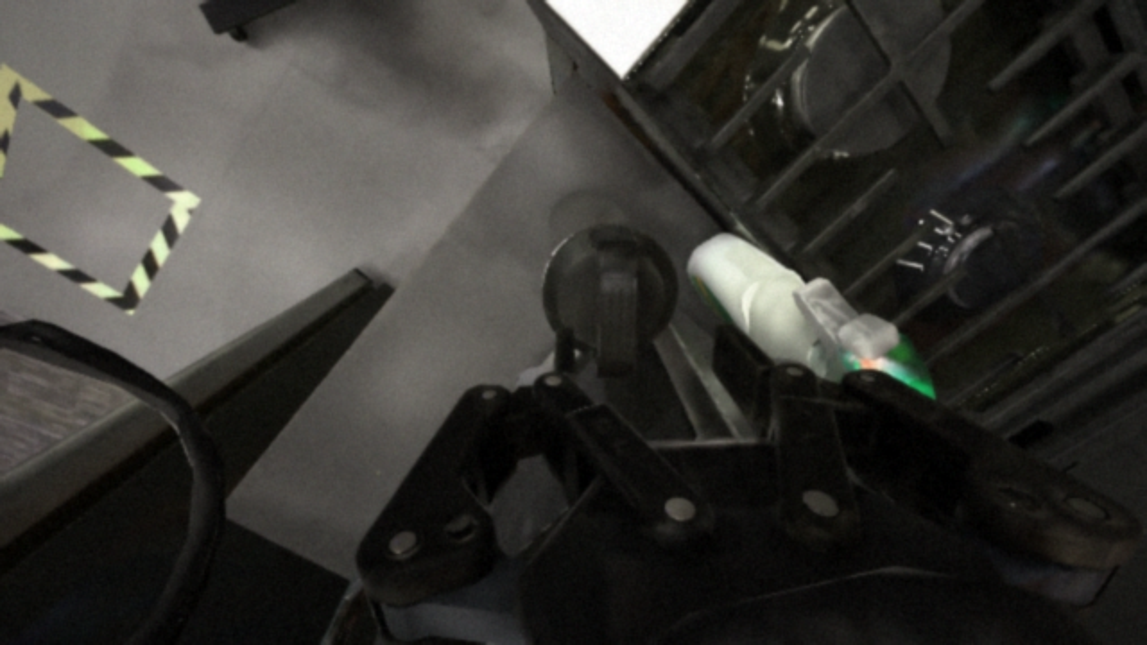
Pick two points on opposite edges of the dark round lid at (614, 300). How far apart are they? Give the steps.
Actual size ≈ 7.4 cm
Endpoints: (552, 257), (661, 333)
Size in the image = sqrt((661 - 552)^2 + (333 - 257)^2) = 133 px
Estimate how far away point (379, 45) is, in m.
1.072
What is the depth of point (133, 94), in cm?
109.7
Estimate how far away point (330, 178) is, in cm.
119.0
